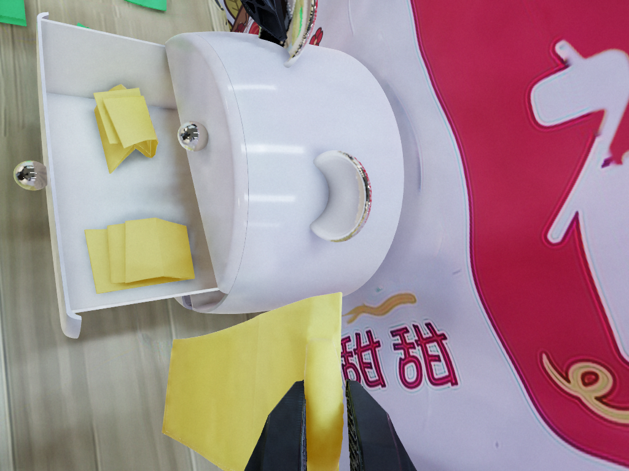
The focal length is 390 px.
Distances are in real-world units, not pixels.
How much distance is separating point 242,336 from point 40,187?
21.0 centimetres

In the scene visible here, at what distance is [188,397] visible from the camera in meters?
0.198

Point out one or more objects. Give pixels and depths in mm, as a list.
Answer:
- yellow strip [142, 264]: 310 mm

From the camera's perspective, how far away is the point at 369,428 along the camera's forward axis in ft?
0.266

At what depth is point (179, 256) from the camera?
0.335 metres

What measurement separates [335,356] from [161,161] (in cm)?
31.9

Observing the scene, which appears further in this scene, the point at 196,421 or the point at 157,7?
the point at 157,7

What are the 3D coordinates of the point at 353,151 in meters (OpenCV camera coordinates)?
(0.029, -0.063, 0.290)

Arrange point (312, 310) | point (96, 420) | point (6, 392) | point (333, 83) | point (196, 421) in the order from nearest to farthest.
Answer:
point (312, 310), point (196, 421), point (333, 83), point (6, 392), point (96, 420)

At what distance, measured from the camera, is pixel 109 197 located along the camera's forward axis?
331mm

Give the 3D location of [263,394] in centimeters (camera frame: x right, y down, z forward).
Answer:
(-1.8, 5.7, 13.7)

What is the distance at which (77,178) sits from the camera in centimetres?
32.1

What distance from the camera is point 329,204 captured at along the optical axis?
279 millimetres

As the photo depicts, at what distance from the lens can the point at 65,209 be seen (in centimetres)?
30.9

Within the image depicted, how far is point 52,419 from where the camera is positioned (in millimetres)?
340

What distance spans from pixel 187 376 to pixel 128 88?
0.273m

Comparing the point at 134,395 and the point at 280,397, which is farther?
the point at 134,395

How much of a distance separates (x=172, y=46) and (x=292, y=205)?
0.167 m
